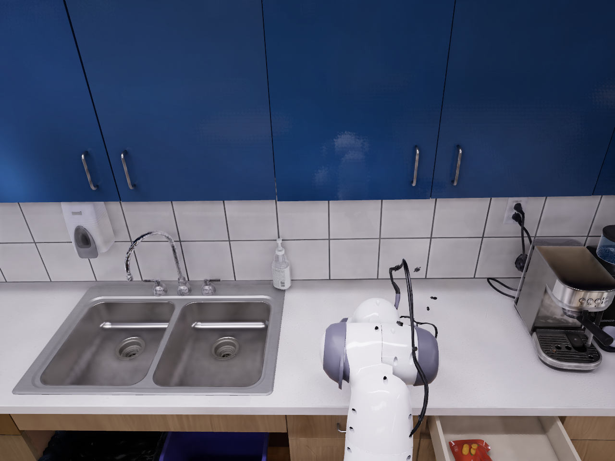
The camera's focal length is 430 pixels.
the camera and the drip tray grid at (583, 357) less than 90 cm apart? Format: JSON

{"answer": false}

Need the camera-distance difference: pixel (123, 403) minus pixel (272, 90). (in centimetres) Format: JSON

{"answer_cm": 25}

What's the straight distance from pixel (152, 414) over to the drip tray grid at (583, 357) in centimetres? Format: JSON

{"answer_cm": 137}

Estimate the true distance between pixel (337, 70) and pixel (272, 90). (in centimetres) Format: JSON

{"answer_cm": 17}

Depth of pixel (417, 133) from the viewer in centimetres? Format: JSON

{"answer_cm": 112}

Tell me how far it is between pixel (417, 133) and pixel (123, 403). (in centimetres) Format: JSON

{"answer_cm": 118}

Depth reading at pixel (79, 337) in centimetres? Format: JSON

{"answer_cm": 166}

How far away does pixel (337, 70) sit from the point where this was shot in centimetres? Format: JSON

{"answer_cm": 105}

